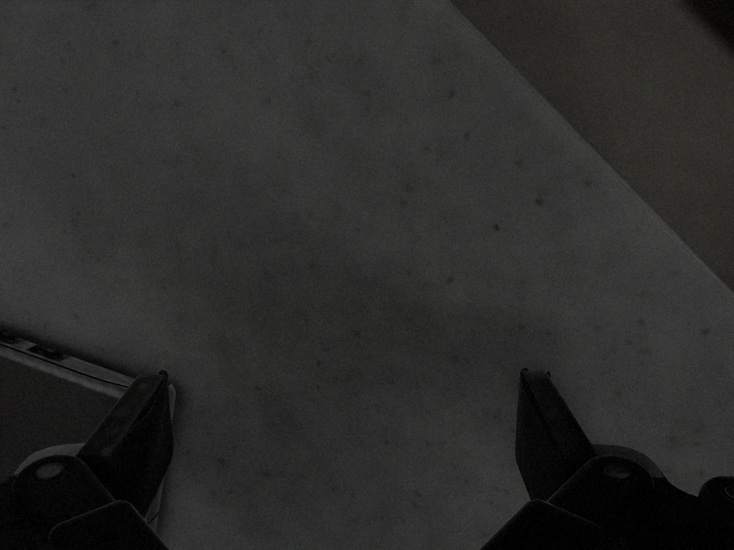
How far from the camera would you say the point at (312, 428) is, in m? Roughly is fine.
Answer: 0.23 m.
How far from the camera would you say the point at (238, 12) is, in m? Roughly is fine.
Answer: 0.20 m.
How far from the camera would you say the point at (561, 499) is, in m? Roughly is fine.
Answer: 0.11 m.
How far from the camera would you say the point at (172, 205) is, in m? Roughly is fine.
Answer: 0.22 m.
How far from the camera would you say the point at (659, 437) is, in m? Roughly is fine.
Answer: 0.19 m.
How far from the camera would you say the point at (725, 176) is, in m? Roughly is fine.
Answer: 0.32 m.
